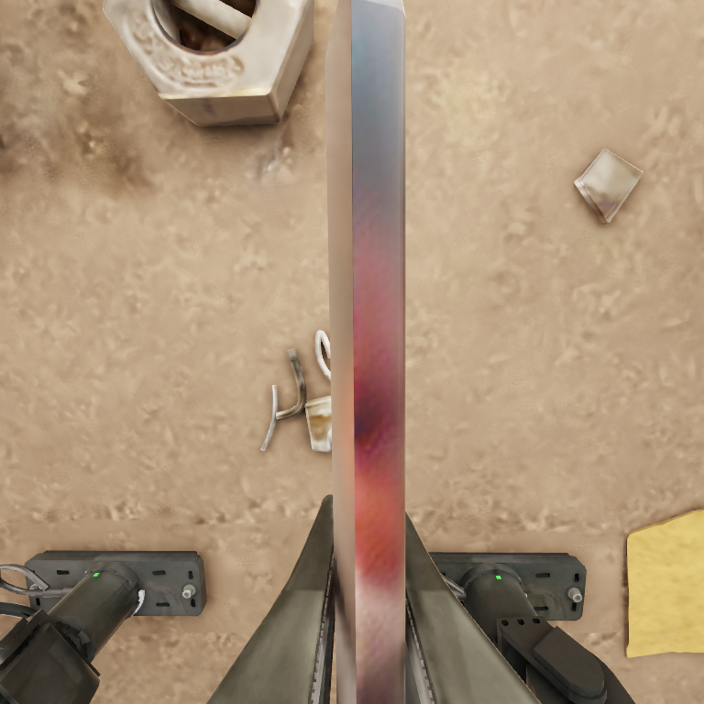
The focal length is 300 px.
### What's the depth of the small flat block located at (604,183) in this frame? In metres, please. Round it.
0.28

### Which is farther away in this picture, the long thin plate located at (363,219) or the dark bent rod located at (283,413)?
dark bent rod

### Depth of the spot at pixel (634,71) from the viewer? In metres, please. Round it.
0.28

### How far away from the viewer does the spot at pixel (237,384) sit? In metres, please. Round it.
0.33

